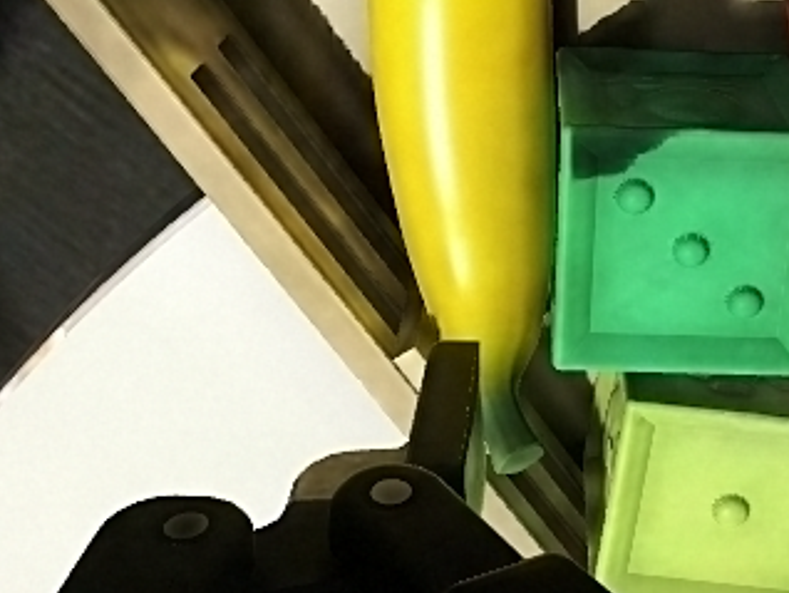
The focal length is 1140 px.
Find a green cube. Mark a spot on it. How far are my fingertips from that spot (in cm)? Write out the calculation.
Where the fingertips would meet: pixel (733, 380), depth ≈ 17.0 cm
Green cube: pixel (663, 214), depth ≈ 22.5 cm
Ahead = object depth - fingertip depth = 22.5 - 17.0 = 5.5 cm
Right of the fingertips ≈ -0.6 cm
Down from the fingertips ≈ -2.1 cm
Straight-line distance = √(ahead² + right² + down²) = √(5.5² + (-0.6)² + (-2.1)²) = 5.9 cm
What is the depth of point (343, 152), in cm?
27.2
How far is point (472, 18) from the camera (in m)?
0.23
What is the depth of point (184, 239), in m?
0.29
